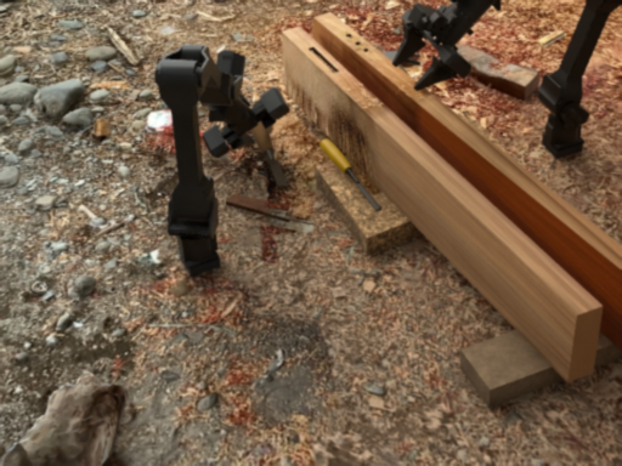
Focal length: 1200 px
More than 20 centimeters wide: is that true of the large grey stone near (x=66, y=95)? no
